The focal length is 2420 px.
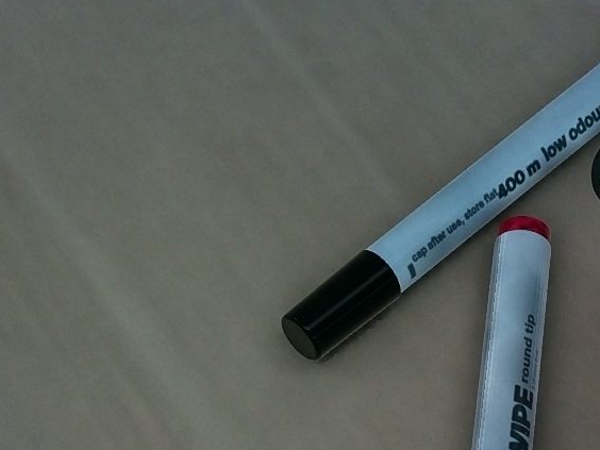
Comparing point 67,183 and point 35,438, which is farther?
point 67,183

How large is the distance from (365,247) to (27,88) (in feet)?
0.382

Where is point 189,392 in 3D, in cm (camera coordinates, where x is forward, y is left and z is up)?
(66.0, 3.0, -4.6)

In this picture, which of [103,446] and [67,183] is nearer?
[103,446]

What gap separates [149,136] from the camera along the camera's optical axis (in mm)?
712

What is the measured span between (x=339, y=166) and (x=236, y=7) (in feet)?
0.226

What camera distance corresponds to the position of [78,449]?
2.131 feet

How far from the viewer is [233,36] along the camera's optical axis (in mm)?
735

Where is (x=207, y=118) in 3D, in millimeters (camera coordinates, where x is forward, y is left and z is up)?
(716, 27, 32)

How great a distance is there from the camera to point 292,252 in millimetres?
687

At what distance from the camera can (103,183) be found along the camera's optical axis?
2.304 ft

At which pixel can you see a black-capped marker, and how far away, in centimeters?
(465, 211), 67.6 centimeters

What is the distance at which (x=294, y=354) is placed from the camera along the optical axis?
667 mm

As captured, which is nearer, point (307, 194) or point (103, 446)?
point (103, 446)

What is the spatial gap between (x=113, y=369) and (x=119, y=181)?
6.5cm

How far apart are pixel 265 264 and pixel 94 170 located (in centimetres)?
6.1

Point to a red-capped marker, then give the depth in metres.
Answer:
[525,305], 0.655 metres

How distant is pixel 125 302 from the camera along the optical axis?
677mm

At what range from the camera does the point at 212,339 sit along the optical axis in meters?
0.670
